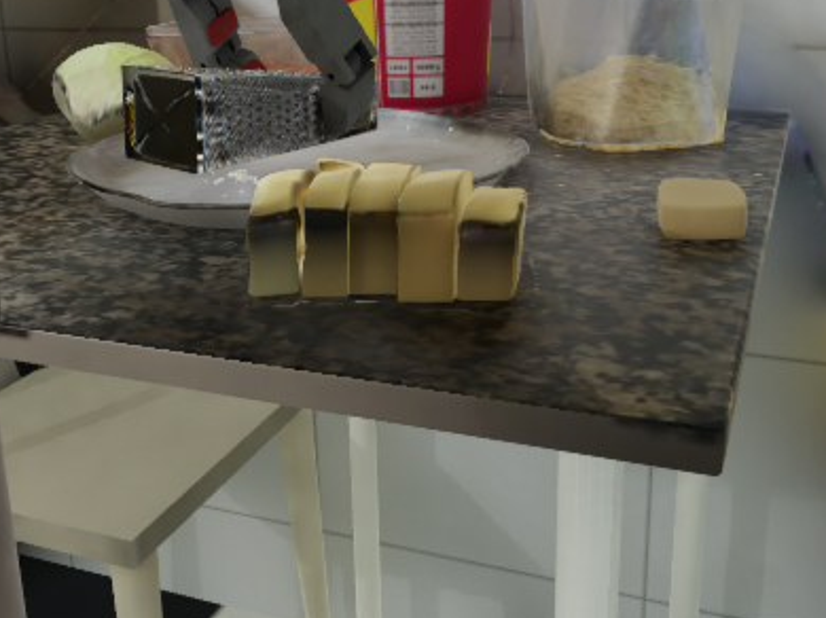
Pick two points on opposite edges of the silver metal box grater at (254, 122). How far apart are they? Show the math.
Physical size ≈ 19.1 cm
Endpoints: (122, 117), (376, 128)
Size in pixels = √((376 − 122)² + (128 − 117)²) = 254 px
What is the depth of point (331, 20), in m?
0.692
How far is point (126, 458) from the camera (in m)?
1.098
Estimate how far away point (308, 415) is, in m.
1.279
